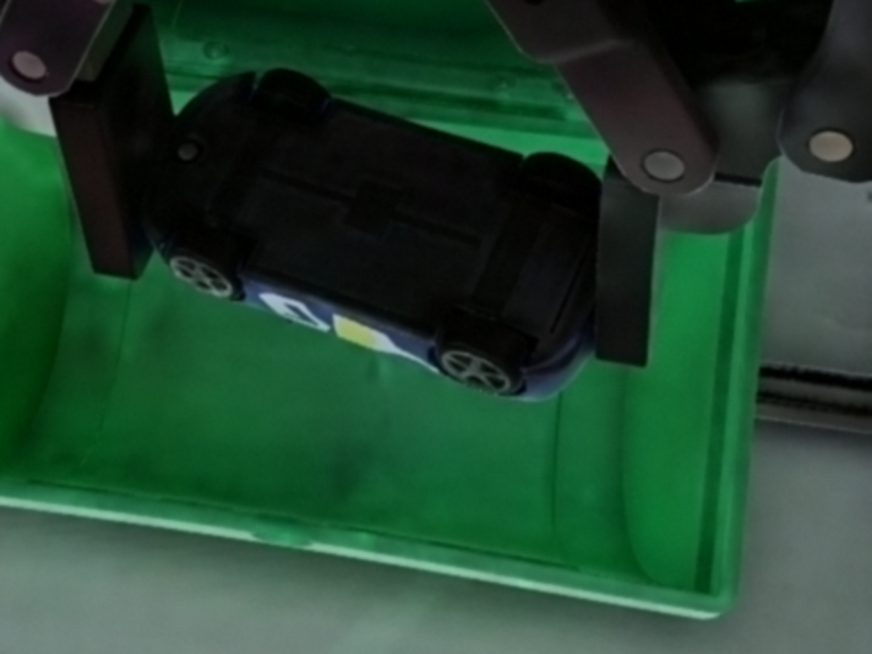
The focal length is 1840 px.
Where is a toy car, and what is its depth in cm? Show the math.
Pixel: (246, 194)
Opposite edges: (346, 340), (418, 123)
Size in pixels = sqrt((418 - 346)^2 + (340 - 123)^2) = 229 px
Real size ≈ 3.3 cm
Depth = focal length * real size / size in pixels = 1840 * 3.3 / 229 = 26.5 cm
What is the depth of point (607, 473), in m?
0.318
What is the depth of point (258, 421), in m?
0.326
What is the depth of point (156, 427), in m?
0.326
